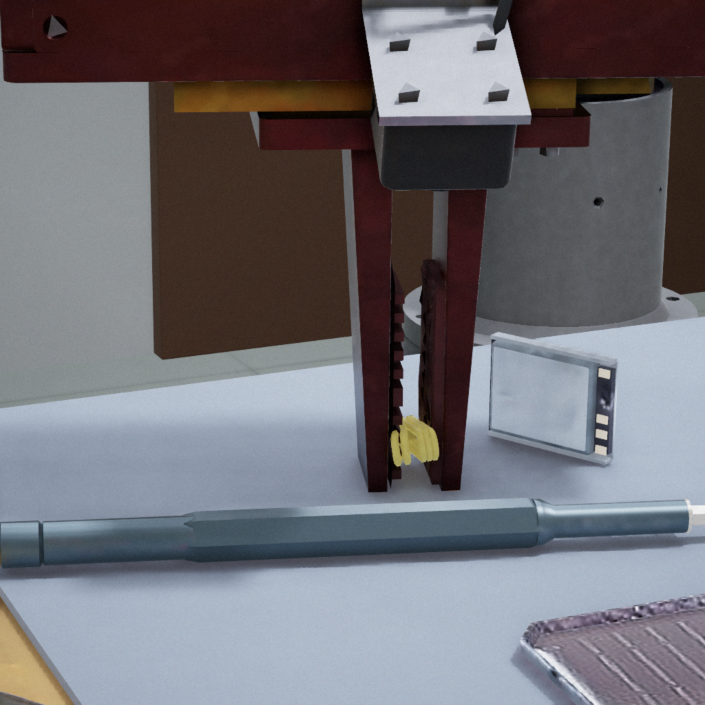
Please tell me the depth of the yellow rubber bands at (423, 447) as seen from the camera. (Unit: millimeters)
=> 439
How distant is the silver battery at (582, 407) from the yellow rubber bands at (423, 447), in millimeters?
=> 42
How far is the silver battery at (582, 407) from where the picture was taken, in millimeters?
=> 462
So how far away from us is the spot at (495, 33) in this picture, in millimeters?
=> 399
How far into the scene is the precision screwdriver at (329, 536), counting from the camera, in millimeters?
=> 409
